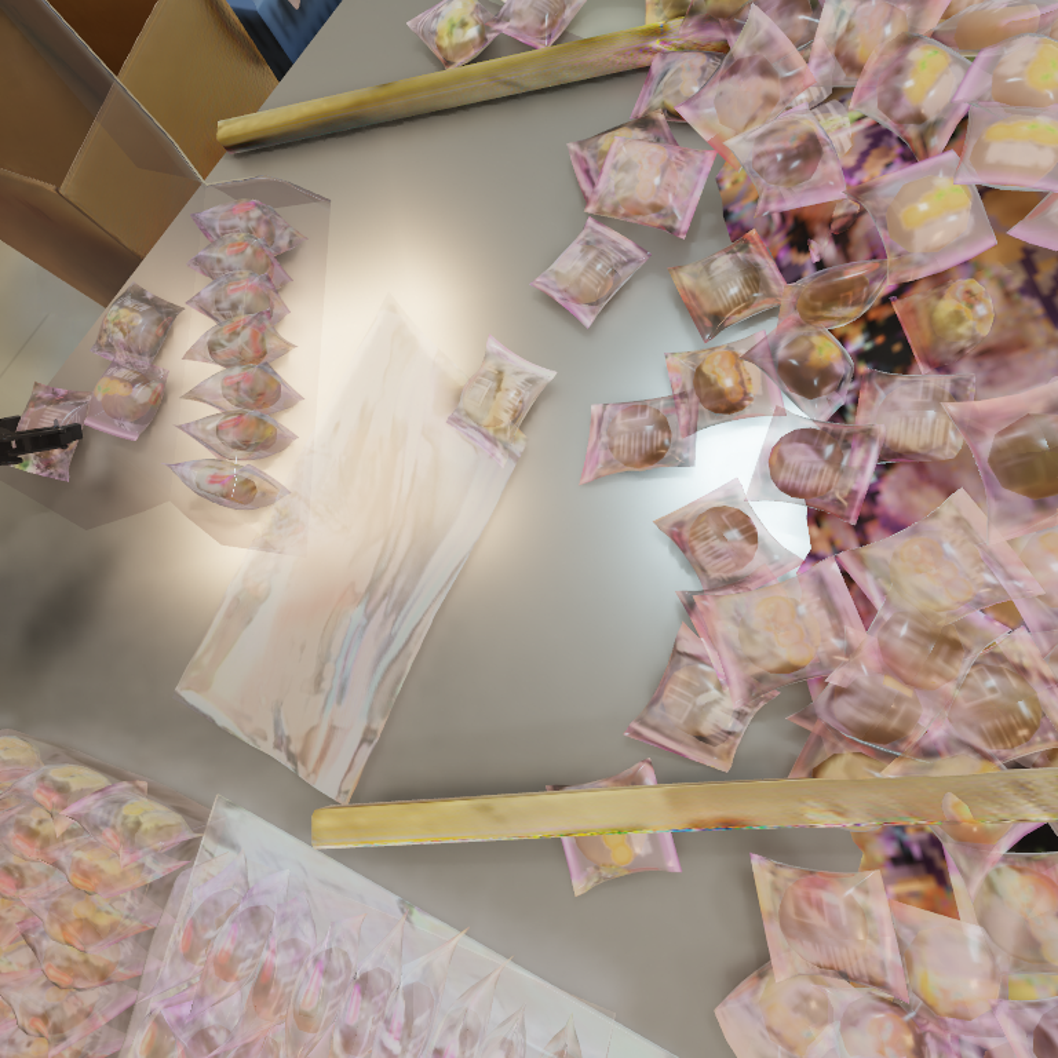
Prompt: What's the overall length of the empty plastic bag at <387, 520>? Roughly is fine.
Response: 37cm.

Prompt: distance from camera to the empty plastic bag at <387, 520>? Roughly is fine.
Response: 61cm.

